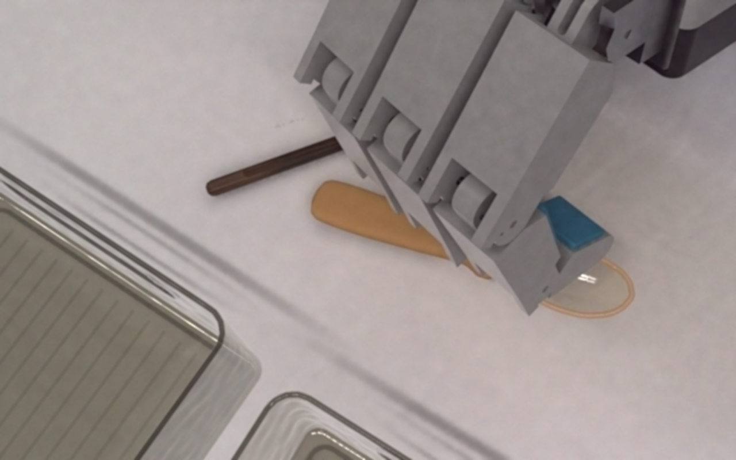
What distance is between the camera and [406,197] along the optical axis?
334 millimetres

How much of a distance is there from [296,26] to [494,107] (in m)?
0.192

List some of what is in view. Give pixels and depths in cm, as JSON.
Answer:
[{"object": "brown wooden chopstick", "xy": [305, 157], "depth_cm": 42.1}]

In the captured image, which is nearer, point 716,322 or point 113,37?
point 716,322

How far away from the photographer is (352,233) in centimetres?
41.0

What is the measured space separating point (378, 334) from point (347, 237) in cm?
4.3

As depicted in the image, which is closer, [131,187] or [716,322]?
[716,322]

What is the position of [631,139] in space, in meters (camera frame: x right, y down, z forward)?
(0.110, -0.038, 0.419)

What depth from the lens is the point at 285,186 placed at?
42.5 cm

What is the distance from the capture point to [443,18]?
28.7 centimetres

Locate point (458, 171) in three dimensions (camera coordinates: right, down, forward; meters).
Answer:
(0.026, -0.017, 0.295)

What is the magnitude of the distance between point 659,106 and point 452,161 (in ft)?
0.554

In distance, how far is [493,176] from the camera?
27.9cm

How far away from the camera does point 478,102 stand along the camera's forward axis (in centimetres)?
28.0

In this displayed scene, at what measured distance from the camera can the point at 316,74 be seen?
329 millimetres

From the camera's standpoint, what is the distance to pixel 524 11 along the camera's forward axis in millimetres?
282

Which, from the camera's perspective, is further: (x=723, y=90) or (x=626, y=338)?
(x=723, y=90)

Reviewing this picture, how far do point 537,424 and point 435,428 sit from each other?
3.9 cm
